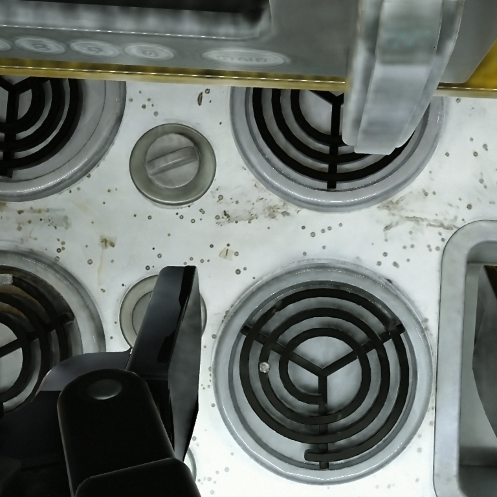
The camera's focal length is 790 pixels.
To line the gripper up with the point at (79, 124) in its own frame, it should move 14.3 centimetres to the left and 5.4 centimetres down.
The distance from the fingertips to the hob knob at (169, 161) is 34.5 centimetres.
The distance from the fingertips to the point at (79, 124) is 38.8 centimetres.
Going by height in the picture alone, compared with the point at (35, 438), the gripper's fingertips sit higher.
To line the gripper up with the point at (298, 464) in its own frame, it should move 0.5 centimetres to the left and 23.7 centimetres down.
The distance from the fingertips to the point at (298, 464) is 34.6 centimetres.
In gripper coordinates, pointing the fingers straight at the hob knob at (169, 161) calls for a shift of 8.3 centimetres to the left and 7.0 centimetres down.
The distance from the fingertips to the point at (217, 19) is 10.7 centimetres.
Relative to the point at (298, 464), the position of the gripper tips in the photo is higher.
